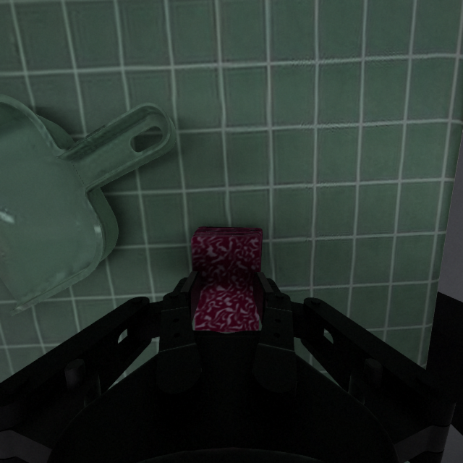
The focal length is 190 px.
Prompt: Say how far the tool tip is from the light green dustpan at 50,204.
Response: around 6.5 inches

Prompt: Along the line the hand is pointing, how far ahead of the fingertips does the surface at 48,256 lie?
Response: around 1.0 inches

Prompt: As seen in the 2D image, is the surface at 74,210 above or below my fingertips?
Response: above

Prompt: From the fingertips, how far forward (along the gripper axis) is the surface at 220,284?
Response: around 0.4 inches

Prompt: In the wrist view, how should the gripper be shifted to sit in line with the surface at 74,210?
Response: left 5.2 inches, then up 2.3 inches

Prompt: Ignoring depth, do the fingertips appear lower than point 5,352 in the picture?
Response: no

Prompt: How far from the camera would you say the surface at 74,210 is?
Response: around 6.4 inches

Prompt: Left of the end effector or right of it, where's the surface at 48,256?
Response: left

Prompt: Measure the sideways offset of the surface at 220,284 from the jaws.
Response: left 0.2 inches

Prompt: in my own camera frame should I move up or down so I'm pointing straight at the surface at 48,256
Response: up

